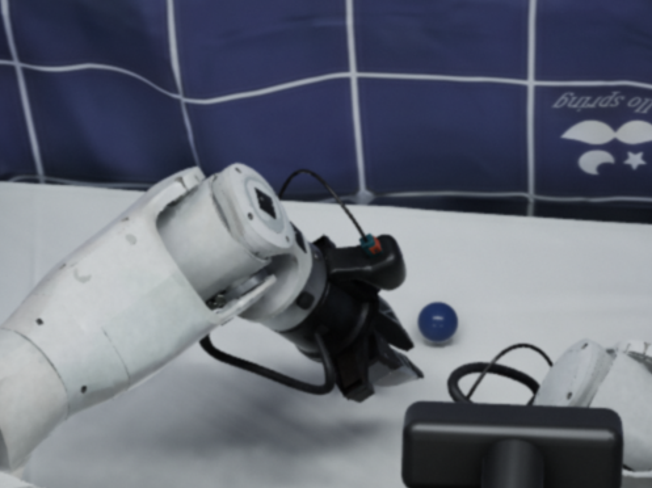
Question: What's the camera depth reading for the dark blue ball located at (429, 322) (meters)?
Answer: About 2.26 meters.

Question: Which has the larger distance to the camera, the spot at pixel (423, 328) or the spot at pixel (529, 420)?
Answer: The spot at pixel (423, 328).

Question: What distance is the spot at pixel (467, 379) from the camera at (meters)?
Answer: About 2.26 meters.

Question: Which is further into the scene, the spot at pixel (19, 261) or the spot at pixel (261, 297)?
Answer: The spot at pixel (19, 261).

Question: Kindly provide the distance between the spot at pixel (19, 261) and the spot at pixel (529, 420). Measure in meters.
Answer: About 0.93 meters.

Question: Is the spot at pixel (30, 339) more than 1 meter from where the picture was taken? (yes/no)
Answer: Yes.

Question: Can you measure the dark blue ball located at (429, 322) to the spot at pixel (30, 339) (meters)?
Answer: About 0.51 meters.

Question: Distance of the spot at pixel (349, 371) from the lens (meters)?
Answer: About 2.07 meters.

